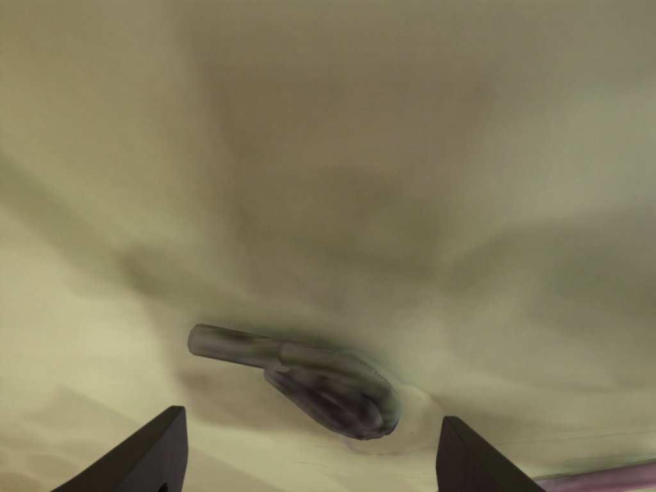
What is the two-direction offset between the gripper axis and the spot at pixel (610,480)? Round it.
0.08 metres right and 0.03 metres down
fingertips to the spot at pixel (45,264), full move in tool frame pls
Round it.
0.05 metres left, 0.04 metres up and 0.01 metres forward
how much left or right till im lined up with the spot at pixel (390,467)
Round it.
0.02 metres right
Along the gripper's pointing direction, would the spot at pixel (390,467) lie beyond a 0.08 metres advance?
no
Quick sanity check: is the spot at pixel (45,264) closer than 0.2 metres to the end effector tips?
yes
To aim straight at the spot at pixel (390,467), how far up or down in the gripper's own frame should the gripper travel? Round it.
0.05 metres down
